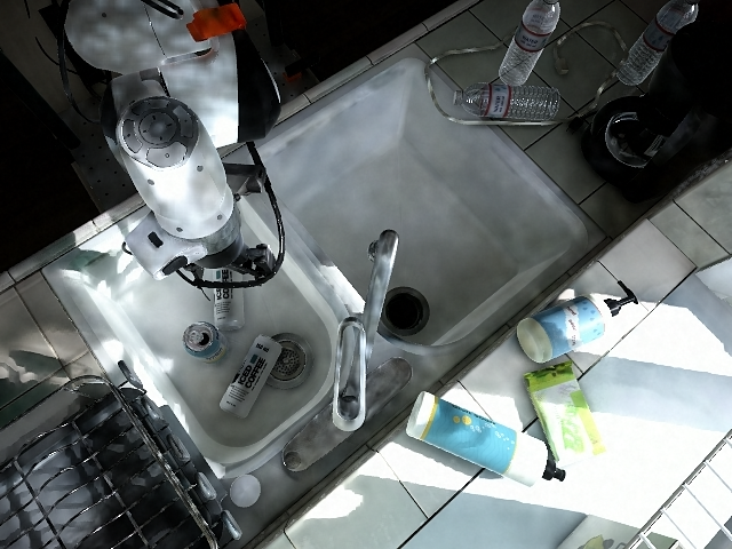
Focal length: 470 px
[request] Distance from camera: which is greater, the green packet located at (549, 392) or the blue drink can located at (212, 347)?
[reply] The blue drink can
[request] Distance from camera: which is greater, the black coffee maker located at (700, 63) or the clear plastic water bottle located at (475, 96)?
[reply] The clear plastic water bottle
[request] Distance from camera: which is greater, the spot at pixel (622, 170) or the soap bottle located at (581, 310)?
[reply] The spot at pixel (622, 170)
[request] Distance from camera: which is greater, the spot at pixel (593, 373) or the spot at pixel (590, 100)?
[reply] The spot at pixel (590, 100)
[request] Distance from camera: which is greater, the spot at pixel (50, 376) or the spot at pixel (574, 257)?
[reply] The spot at pixel (574, 257)
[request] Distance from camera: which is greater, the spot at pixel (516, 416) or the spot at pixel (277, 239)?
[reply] The spot at pixel (277, 239)
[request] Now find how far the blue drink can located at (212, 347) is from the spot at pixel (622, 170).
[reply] ~829 millimeters
